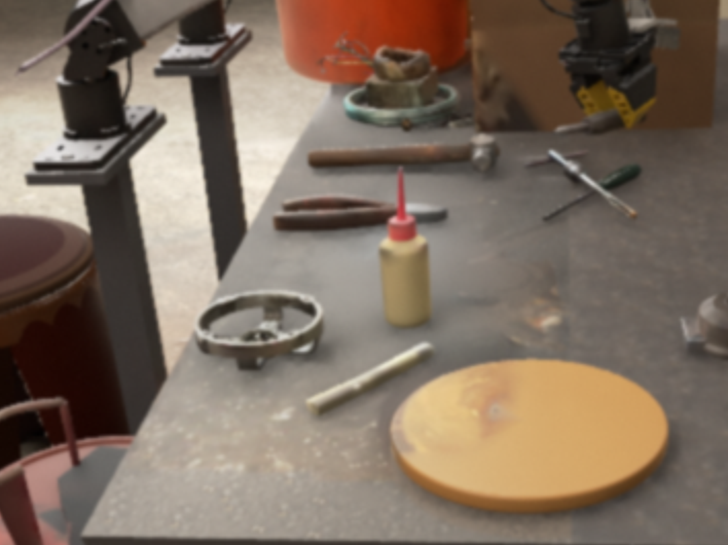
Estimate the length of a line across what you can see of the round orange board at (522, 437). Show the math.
Physical size ≈ 19.6 cm
Opposite edges: (391, 437), (667, 437)
Apparent size = 667 - 391 = 276 px
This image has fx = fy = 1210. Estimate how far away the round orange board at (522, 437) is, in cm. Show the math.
Depth = focal length × physical size / apparent size = 1210 × 19.6 / 276 = 85.9 cm
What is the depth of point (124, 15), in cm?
118.6
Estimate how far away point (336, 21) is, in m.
1.733
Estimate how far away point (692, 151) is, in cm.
145.2
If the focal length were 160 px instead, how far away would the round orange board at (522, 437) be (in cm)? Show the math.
Depth = focal length × physical size / apparent size = 160 × 19.6 / 276 = 11.4 cm
